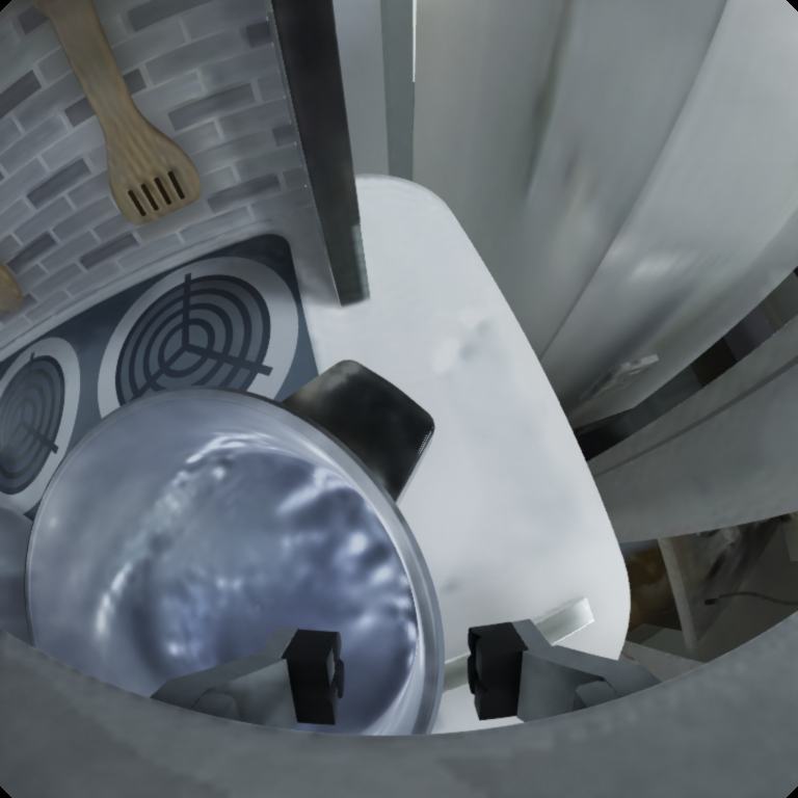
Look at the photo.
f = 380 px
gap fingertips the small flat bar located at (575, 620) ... 7.2 centimeters
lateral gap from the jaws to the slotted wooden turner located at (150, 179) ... Left by 12.4 centimeters
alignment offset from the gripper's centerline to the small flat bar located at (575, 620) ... Right by 6.1 centimeters; down by 1.4 centimeters
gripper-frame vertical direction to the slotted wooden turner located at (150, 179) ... Up
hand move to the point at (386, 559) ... Left by 0.6 centimeters; up by 1.2 centimeters; forward by 4.5 centimeters
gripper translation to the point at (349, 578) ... Left by 1.9 centimeters; up by 0.5 centimeters; forward by 4.3 centimeters
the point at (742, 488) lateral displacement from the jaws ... Right by 32.3 centimeters
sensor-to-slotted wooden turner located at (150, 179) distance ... 13.9 centimeters
